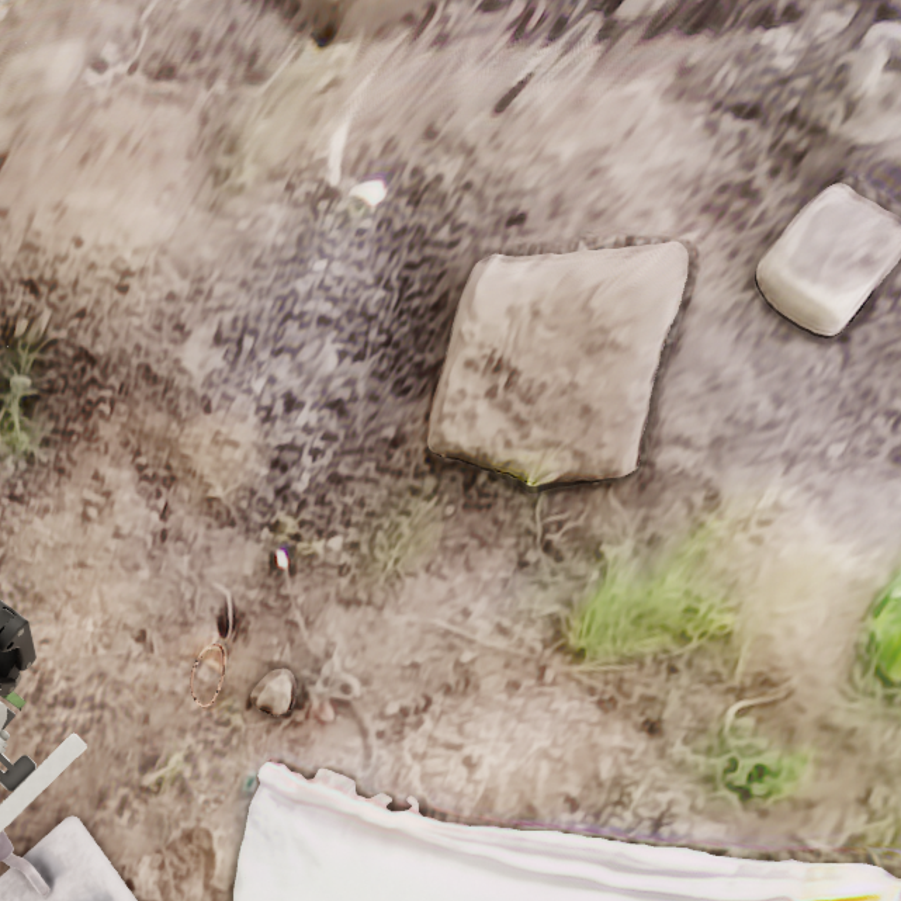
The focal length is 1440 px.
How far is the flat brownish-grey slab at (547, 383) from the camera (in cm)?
145.8
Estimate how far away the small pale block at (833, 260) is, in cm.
149.3
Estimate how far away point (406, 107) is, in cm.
164.5
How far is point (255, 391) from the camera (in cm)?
141.9
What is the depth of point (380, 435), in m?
1.384
